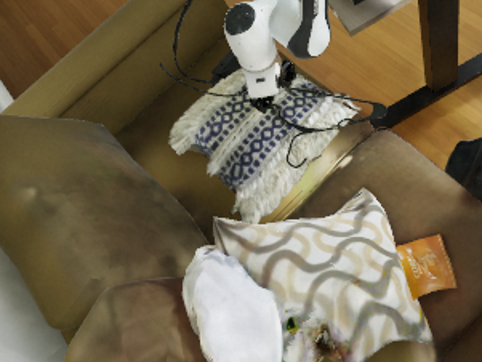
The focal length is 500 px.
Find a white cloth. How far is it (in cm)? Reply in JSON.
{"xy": [245, 313], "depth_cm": 108.3}
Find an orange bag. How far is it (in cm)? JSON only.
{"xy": [426, 277], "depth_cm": 124.8}
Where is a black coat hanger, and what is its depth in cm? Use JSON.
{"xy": [378, 108], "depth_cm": 136.1}
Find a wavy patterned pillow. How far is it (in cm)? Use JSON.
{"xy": [346, 277], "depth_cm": 112.3}
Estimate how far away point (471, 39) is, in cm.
204.5
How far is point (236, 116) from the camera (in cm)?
146.0
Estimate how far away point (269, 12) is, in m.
1.030
